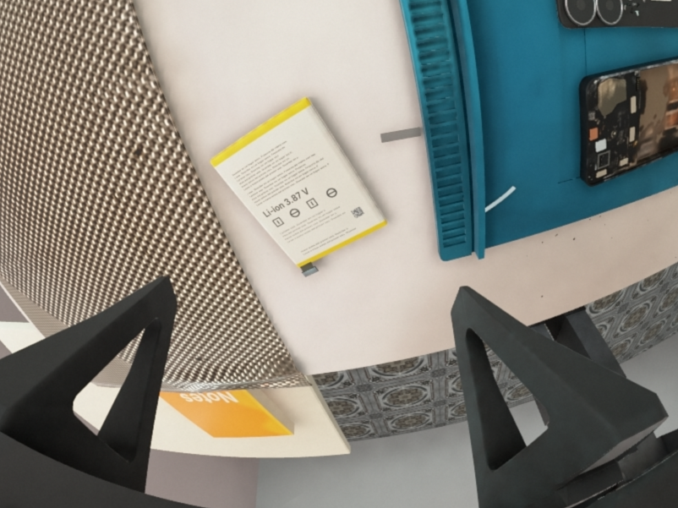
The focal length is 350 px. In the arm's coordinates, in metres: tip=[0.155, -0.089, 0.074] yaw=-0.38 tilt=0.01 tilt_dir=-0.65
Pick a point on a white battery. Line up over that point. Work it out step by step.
White battery: pixel (315, 173)
Spot straight below the gripper: (317, 179)
Offset right in the image ≈ -0.001 m
Offset up in the image ≈ 0.004 m
Image right, in the arm's axes = (cos(yaw), sin(yaw)) = (cos(-0.38), sin(-0.38)) = (0.929, -0.371)
Image up, in the arm's axes = (-sin(yaw), cos(yaw)) = (0.371, 0.929)
Move = offset right × image right + offset up × image up = -0.001 × (0.929, -0.371) + 0.004 × (0.371, 0.929) = (0.001, 0.004) m
Target = tip + move = (0.155, -0.089) + (0.001, 0.004) = (0.156, -0.085) m
Distance to move = √(0.001² + 0.004²) = 0.004 m
Lined up before moving (within 0.02 m)? 0.004 < 0.02, so yes
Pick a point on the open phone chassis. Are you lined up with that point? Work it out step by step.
Open phone chassis: pixel (631, 109)
Spot straight below the gripper: (317, 179)
Offset right in the image ≈ 0.197 m
Offset up in the image ≈ 0.067 m
Image right, in the arm's axes = (cos(yaw), sin(yaw)) = (cos(-0.38), sin(-0.38)) = (0.929, -0.371)
Image up, in the arm's axes = (-sin(yaw), cos(yaw)) = (0.371, 0.929)
Move = offset right × image right + offset up × image up = 0.197 × (0.929, -0.371) + 0.067 × (0.371, 0.929) = (0.208, -0.011) m
Target = tip + move = (0.155, -0.089) + (0.208, -0.011) = (0.363, -0.100) m
Distance to move = √(0.208² + (-0.011)²) = 0.208 m
Lined up (within 0.02 m)? 0.208 ≥ 0.02, so no
